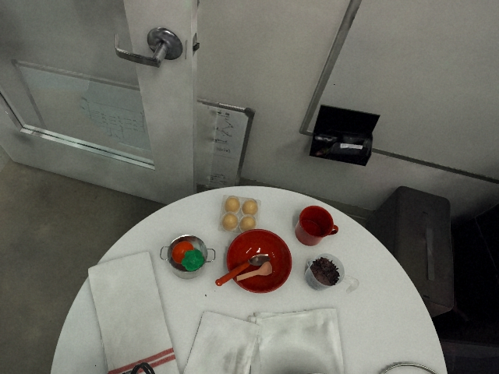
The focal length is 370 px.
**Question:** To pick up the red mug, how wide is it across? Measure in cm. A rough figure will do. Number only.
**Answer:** 11

